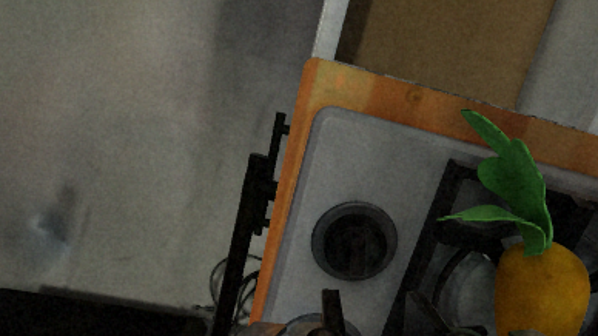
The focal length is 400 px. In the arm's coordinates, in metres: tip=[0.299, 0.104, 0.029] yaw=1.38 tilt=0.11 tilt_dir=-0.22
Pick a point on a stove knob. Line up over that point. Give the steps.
Stove knob: at (358, 255)
Where the gripper would land: (359, 265)
Offset right in the picture ≈ -0.001 m
Offset up in the picture ≈ 0.006 m
Picture right, in the arm's axes = (cos(yaw), sin(yaw)) = (cos(1.38), sin(1.38)) = (0.190, 0.982)
Picture up, in the arm's axes = (-sin(yaw), cos(yaw)) = (-0.982, 0.190)
Move = offset right × picture right + offset up × picture up = -0.001 × (0.190, 0.982) + 0.006 × (-0.982, 0.190) = (-0.006, 0.000) m
Goal = tip + move = (0.299, 0.104) + (-0.006, 0.000) = (0.293, 0.104) m
Length of the move = √((-0.006)² + 0.000²) = 0.006 m
Lined up already (within 0.02 m)? 0.006 < 0.02, so yes
